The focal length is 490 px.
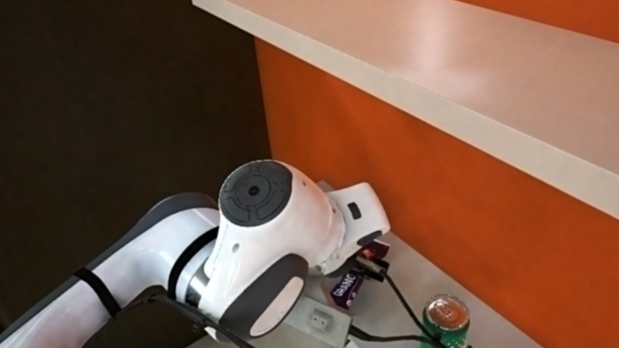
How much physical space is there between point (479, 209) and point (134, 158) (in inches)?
26.36

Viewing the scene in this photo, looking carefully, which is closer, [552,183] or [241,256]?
[552,183]

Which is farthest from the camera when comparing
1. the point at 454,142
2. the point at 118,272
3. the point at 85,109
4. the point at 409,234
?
the point at 85,109

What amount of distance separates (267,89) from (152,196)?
0.331 m

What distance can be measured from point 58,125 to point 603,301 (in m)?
0.874

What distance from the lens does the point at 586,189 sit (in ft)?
0.926

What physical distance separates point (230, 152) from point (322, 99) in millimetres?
317

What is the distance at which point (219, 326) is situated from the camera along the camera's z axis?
17.23 inches

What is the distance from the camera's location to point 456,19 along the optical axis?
49.3cm

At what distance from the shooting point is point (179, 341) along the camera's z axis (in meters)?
1.290

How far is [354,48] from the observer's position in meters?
0.440

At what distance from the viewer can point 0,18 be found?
758mm

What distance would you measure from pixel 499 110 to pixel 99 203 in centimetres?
85.9

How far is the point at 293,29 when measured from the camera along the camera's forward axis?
0.491 meters

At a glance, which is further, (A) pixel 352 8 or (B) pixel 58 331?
(A) pixel 352 8

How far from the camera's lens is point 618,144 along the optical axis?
0.287 metres

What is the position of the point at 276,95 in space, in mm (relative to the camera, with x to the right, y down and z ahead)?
(-68, -167, 1033)

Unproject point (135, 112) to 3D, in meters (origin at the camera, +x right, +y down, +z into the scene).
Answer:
(-0.329, -0.117, 0.945)

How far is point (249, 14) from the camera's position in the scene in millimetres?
552

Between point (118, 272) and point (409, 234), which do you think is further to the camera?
point (409, 234)

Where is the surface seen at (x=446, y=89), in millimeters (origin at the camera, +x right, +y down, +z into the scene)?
(104, -65, 362)

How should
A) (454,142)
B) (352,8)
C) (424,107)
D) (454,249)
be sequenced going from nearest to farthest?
(424,107), (352,8), (454,142), (454,249)

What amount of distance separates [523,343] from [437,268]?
17.1 cm
